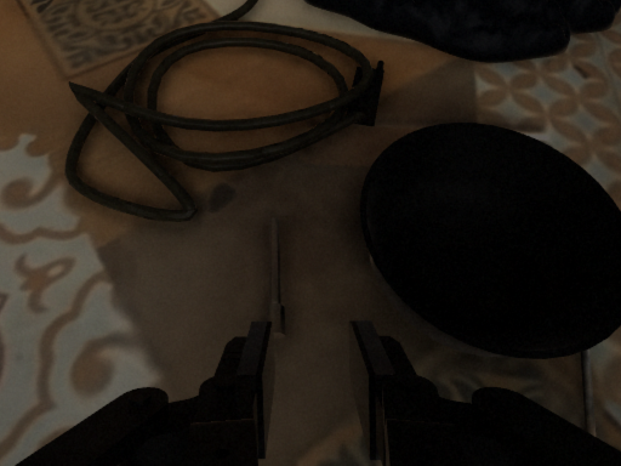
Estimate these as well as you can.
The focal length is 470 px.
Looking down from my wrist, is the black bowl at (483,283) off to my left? No.
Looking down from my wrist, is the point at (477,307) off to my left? No.
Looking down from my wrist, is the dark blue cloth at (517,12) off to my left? No.
